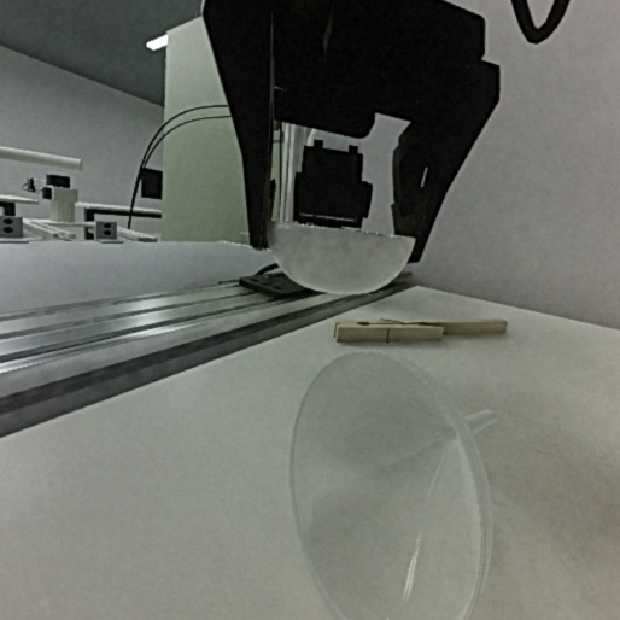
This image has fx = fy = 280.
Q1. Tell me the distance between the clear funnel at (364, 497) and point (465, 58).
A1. approx. 16.1 cm

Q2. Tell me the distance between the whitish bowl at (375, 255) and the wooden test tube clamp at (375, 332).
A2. approx. 14.0 cm

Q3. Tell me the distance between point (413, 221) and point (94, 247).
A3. approx. 60.3 cm

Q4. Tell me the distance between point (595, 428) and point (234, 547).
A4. approx. 17.3 cm

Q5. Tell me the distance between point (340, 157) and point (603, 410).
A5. approx. 30.2 cm

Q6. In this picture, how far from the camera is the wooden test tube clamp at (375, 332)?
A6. approx. 22.3 cm

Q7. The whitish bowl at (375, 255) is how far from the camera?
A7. approx. 9.2 cm

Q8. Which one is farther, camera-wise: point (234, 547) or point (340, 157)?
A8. point (340, 157)

